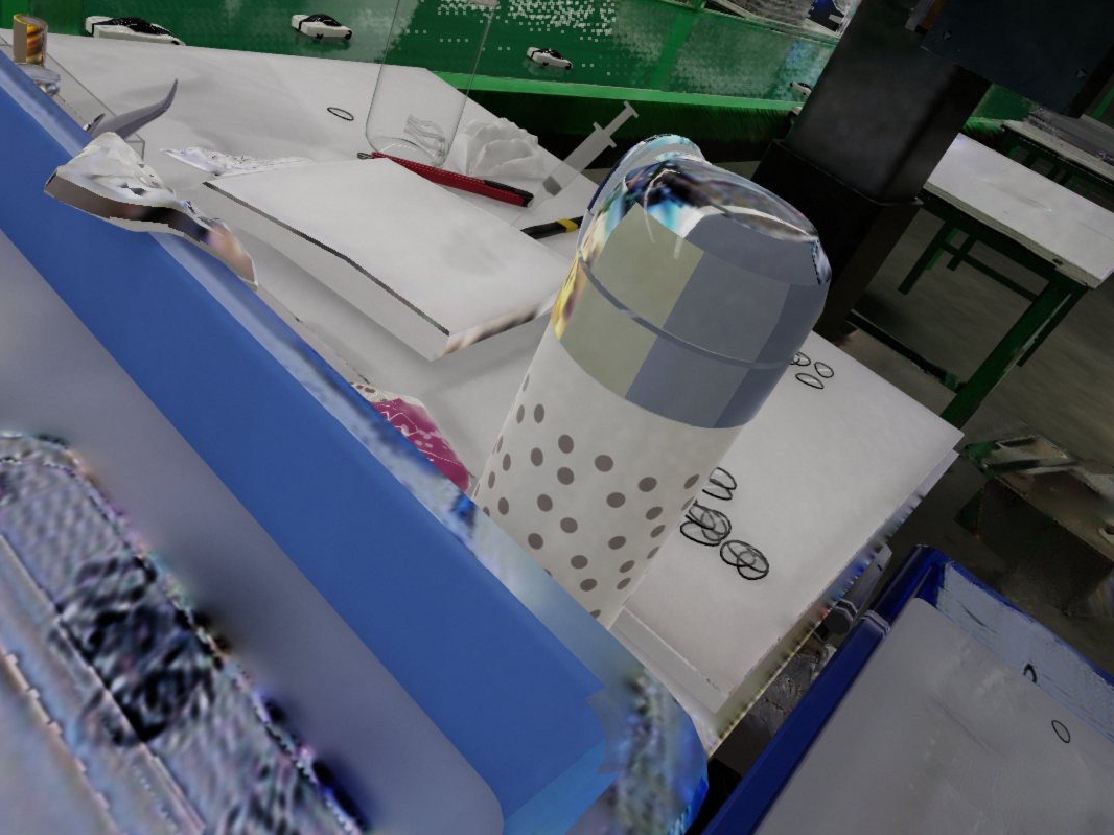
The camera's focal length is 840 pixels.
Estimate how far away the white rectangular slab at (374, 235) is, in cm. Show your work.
Actual size ≈ 15.7 cm
Edges: (269, 171), (521, 324)
Apparent size = √((521 − 269)² + (324 − 171)²) = 295 px
Distance = focal length × actual size ÷ apparent size = 840 × 15.7 ÷ 295 = 44.7 cm
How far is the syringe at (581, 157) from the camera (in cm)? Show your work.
Actual size ≈ 8.1 cm
Edges: (529, 210), (632, 107)
Apparent size = √((632 − 529)² + (210 − 107)²) = 146 px
Distance = focal length × actual size ÷ apparent size = 840 × 8.1 ÷ 146 = 46.6 cm
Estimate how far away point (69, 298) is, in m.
0.31
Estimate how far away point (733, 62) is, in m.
1.85
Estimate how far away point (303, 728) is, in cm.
21.7
